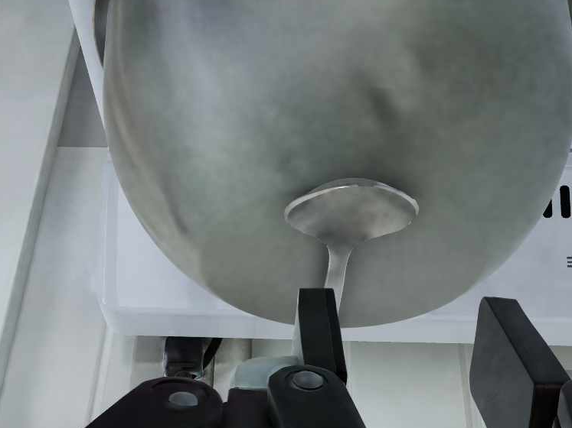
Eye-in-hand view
So how far is the silver spoon at (355, 218) from the spot at pixel (391, 128)?
Answer: 1.4in
Checking: how far is the spot at pixel (391, 128) from my camera right now?
Answer: 10.4in
Range to the silver spoon at (355, 218)?
Answer: 11.1in
Is the spot at pixel (232, 391) out past 2.5in from the camera?
Answer: yep
Is the spot at pixel (505, 278) at a shallower depth than the spot at pixel (195, 209)?
Answer: nope
hey which is further back, the spot at pixel (304, 403) or the spot at pixel (387, 37)
Answer: the spot at pixel (387, 37)
how far away is the spot at pixel (445, 420) from the camera in this shot
Answer: 21.5in
The spot at pixel (304, 403) and the spot at pixel (445, 420): distance?
Answer: 17.8in
